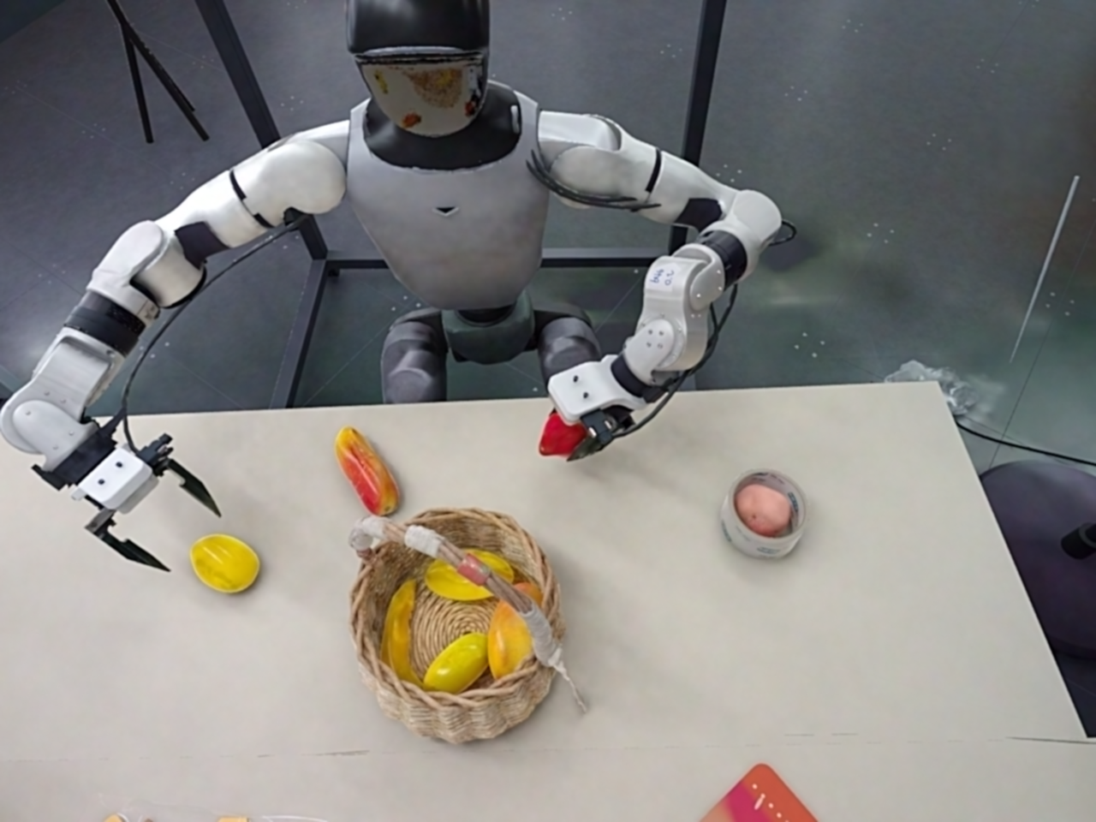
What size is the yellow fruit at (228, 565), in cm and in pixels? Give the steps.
Physical span ≈ 7.2 cm
Edges: (191, 547), (254, 578)
Span in the image = √((254 - 191)² + (578 - 547)²) = 70 px
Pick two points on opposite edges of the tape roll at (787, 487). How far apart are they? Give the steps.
Physical span ≈ 9.7 cm
Edges: (748, 556), (782, 472)
Span in the image = √((782 - 748)² + (556 - 472)²) = 91 px
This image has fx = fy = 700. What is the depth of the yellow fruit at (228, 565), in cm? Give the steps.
Depth = focal length × physical span / span in the image = 700 × 7.2 / 70 = 72.0 cm
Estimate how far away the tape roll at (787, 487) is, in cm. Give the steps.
Depth = focal length × physical span / span in the image = 700 × 9.7 / 91 = 74.6 cm
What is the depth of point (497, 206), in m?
0.710
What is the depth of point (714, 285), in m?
0.668
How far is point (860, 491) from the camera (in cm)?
79.6
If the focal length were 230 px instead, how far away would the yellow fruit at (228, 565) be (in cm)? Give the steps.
Depth = focal length × physical span / span in the image = 230 × 7.2 / 70 = 23.7 cm
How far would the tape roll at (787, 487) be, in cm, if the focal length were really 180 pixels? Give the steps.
Depth = focal length × physical span / span in the image = 180 × 9.7 / 91 = 19.2 cm
